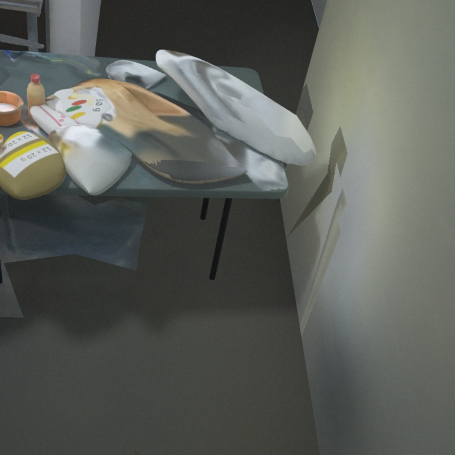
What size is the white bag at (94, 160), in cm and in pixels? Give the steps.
Actual size ≈ 26.9 cm
Opposite edges: (56, 127), (117, 180)
Size in pixels = √((117 − 56)² + (180 − 127)²) = 81 px
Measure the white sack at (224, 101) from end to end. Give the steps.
Actual size ≈ 65.4 cm
Opposite edges: (155, 58), (315, 157)
Size in pixels = √((315 − 155)² + (157 − 58)²) = 188 px
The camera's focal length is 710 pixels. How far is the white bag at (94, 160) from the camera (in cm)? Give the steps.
Distance from the camera = focal length × actual size ÷ size in pixels = 710 × 26.9 ÷ 81 = 235.8 cm
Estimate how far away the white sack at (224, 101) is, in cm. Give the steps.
Distance from the camera = focal length × actual size ÷ size in pixels = 710 × 65.4 ÷ 188 = 247.0 cm
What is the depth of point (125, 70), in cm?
261.2
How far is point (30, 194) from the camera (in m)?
2.11
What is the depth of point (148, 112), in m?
2.44
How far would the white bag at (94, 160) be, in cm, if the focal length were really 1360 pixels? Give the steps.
Distance from the camera = focal length × actual size ÷ size in pixels = 1360 × 26.9 ÷ 81 = 451.7 cm
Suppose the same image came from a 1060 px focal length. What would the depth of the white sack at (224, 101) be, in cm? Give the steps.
Distance from the camera = focal length × actual size ÷ size in pixels = 1060 × 65.4 ÷ 188 = 368.7 cm
